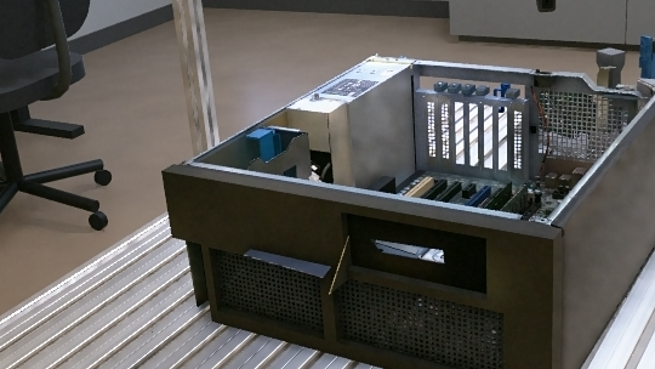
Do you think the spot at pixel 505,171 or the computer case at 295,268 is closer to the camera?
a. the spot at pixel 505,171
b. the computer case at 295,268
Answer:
b. the computer case at 295,268
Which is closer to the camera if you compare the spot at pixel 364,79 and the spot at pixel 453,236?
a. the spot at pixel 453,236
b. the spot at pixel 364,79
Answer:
a. the spot at pixel 453,236
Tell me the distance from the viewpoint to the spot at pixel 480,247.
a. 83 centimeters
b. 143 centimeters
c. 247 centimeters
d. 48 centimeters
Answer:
a. 83 centimeters
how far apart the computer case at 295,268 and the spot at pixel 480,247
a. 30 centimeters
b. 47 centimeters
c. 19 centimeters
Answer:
c. 19 centimeters
